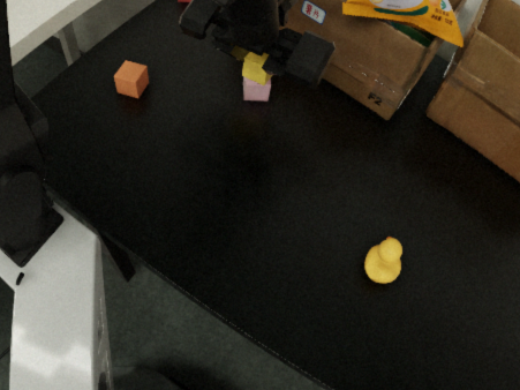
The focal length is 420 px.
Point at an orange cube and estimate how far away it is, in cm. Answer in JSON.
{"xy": [134, 74], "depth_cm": 55.3}
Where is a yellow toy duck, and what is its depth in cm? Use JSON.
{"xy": [386, 268], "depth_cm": 44.3}
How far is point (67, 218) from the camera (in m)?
0.382
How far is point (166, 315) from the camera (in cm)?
110.3
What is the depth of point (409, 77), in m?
0.492
